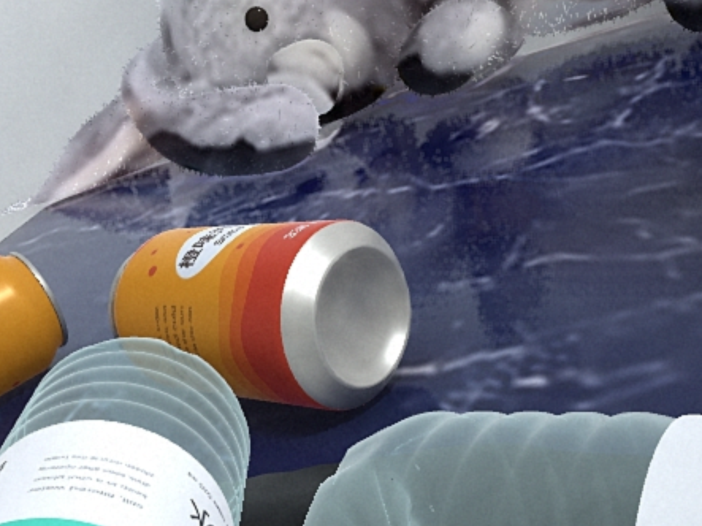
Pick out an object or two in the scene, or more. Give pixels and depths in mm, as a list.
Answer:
- orange soda can (354,306): 336 mm
- grey plush bunny (273,67): 733 mm

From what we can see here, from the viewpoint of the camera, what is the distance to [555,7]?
71.9 cm

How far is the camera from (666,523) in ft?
0.42

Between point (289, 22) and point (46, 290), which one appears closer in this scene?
point (46, 290)

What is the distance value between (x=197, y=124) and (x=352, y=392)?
45.1cm

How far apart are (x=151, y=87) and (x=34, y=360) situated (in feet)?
1.28

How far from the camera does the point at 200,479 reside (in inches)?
8.40

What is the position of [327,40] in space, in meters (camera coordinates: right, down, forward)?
(-0.019, -0.166, 0.730)

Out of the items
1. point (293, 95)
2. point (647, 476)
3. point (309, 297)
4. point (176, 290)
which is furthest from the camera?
point (293, 95)

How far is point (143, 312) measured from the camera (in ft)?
1.17

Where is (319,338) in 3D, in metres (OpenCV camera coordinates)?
(-0.011, 0.025, 0.317)

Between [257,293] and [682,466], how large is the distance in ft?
0.65

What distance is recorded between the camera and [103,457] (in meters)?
0.20

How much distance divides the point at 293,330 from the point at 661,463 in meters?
0.18

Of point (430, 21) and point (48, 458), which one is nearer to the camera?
point (48, 458)

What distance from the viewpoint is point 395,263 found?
338 millimetres

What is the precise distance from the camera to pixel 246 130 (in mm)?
696

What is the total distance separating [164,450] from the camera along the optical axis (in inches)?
8.31
